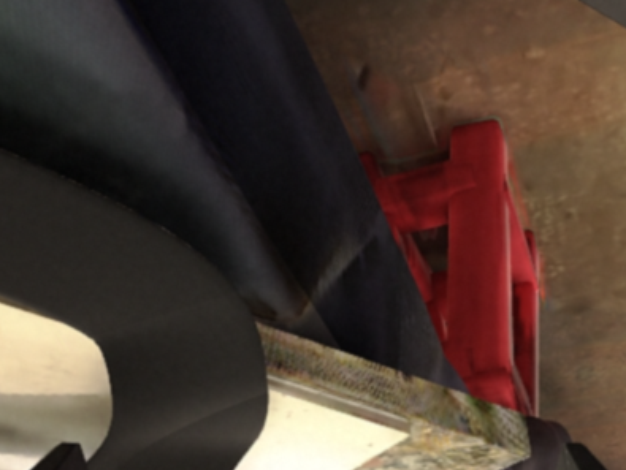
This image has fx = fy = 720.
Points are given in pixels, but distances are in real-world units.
the spot at pixel (x=482, y=34)–the spot at pixel (x=509, y=339) distance - 43.9 cm.
measured depth of the spot at pixel (x=287, y=62) - 29.6 cm.
nearer to lens (the spot at pixel (x=480, y=119) / the spot at pixel (x=292, y=46)) - The spot at pixel (x=292, y=46).
depth of the spot at pixel (x=80, y=30) - 18.9 cm.
the spot at pixel (x=482, y=34) camera depth - 102.7 cm.
the spot at pixel (x=295, y=361) vs the spot at pixel (x=509, y=339) closest - The spot at pixel (x=295, y=361).
line length the spot at pixel (x=80, y=30) to the spot at pixel (x=292, y=46) - 12.4 cm.
